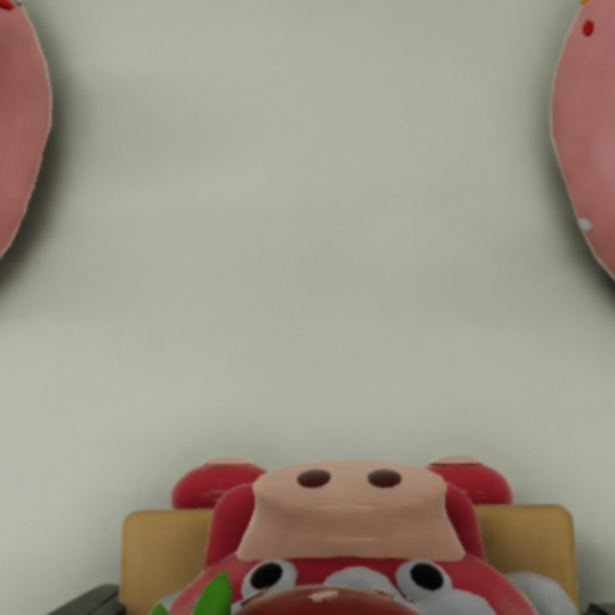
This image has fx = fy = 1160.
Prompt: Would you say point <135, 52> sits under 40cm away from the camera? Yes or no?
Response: yes

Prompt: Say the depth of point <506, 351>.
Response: 15.2cm

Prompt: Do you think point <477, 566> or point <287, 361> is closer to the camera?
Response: point <477, 566>

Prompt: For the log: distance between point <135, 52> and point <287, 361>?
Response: 4.8cm

